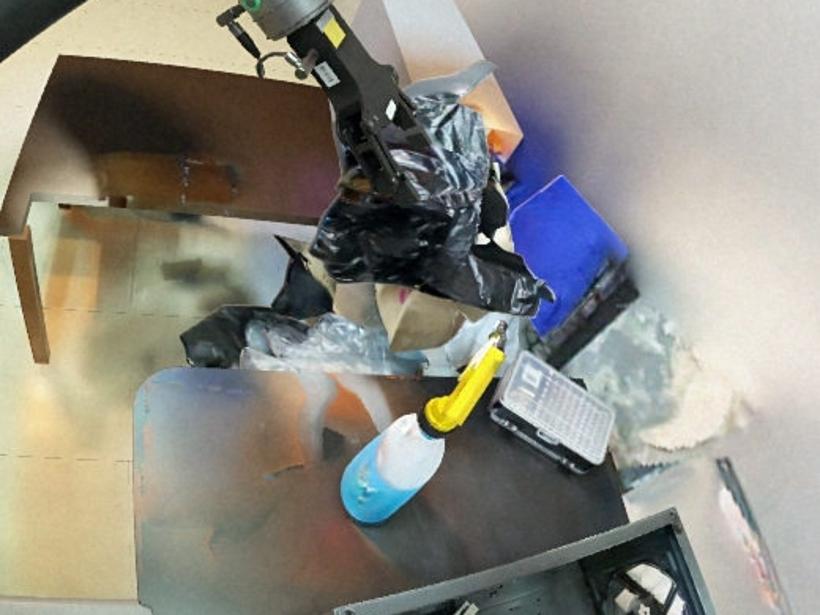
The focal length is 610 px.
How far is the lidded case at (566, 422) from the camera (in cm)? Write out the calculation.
Real span ~ 16.3 cm
Edge pixels: (500, 378), (607, 449)
Span in pixels = sqrt((607 - 500)**2 + (449 - 378)**2) = 128 px
Distance = focal length * real span / span in pixels = 610 * 16.3 / 128 = 77.7 cm
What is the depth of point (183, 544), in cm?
51.5
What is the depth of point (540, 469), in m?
0.718
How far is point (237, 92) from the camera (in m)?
1.323
